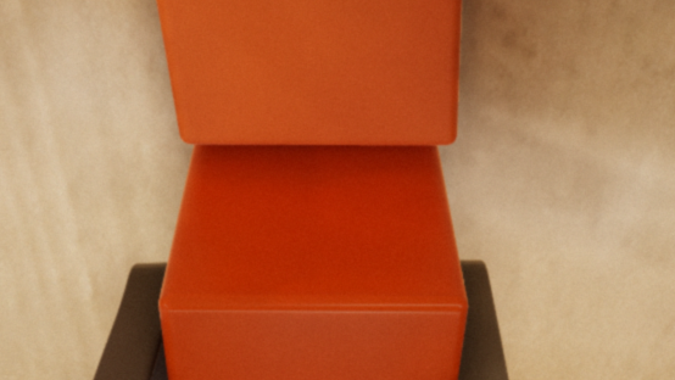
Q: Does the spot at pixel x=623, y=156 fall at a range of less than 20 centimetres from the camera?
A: yes
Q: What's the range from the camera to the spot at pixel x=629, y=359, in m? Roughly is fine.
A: The spot at pixel x=629, y=359 sits about 0.13 metres away.
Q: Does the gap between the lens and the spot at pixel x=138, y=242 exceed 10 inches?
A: no
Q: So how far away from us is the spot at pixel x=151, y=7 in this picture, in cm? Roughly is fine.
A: Maybe 10 centimetres.
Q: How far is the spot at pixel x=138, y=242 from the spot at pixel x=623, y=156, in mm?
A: ~65 millimetres
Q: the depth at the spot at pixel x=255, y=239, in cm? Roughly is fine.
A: Maybe 8 centimetres.
